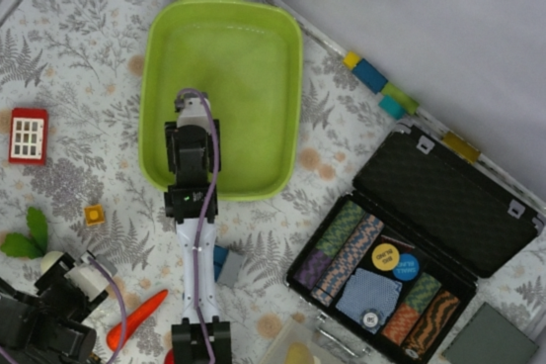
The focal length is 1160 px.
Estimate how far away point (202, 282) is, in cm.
180.2
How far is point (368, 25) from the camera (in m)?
1.951
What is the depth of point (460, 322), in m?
2.127
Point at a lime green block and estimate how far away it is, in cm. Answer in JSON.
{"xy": [390, 88], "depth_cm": 216.2}
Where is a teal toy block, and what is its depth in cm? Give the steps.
Position in the image: (394, 113)
Endpoints: (382, 99), (402, 116)
Span in pixels = sqrt((402 - 382)^2 + (116 - 99)^2) = 26 px
Actual span: about 4.9 cm
Distance = focal length * actual span / span in pixels = 1160 * 4.9 / 26 = 218.6 cm
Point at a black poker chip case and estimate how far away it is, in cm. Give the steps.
Position in the image: (417, 198)
Endpoints: (335, 200), (469, 303)
Span in pixels = sqrt((469 - 335)^2 + (303 - 200)^2) = 169 px
Actual span: about 30.6 cm
Distance = focal length * actual span / span in pixels = 1160 * 30.6 / 169 = 210.0 cm
